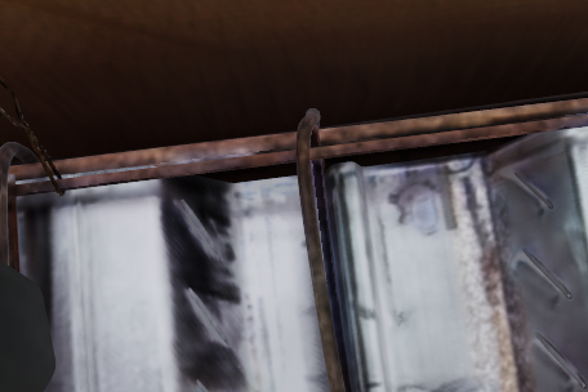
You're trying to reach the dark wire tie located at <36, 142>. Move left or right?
Looks like left.
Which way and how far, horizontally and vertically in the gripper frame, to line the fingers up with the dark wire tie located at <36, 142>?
You'd move 16.1 cm to the left and 7.2 cm down.
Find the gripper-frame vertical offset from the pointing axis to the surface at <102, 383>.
The gripper's vertical error to the surface at <102, 383>, expressed in its own frame, is 18.0 cm down.
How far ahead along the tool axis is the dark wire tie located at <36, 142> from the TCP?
About 27.9 cm, forward only.
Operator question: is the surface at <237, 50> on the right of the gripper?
no
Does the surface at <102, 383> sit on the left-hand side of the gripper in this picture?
yes
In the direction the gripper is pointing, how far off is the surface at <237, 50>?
35.6 cm in the pointing direction.
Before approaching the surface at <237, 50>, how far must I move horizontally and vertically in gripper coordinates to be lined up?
To line the gripper up with the surface at <237, 50> in its own frame, it should move 7.9 cm to the left and 4.5 cm down.
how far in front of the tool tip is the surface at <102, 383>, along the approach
24.4 cm in the pointing direction.
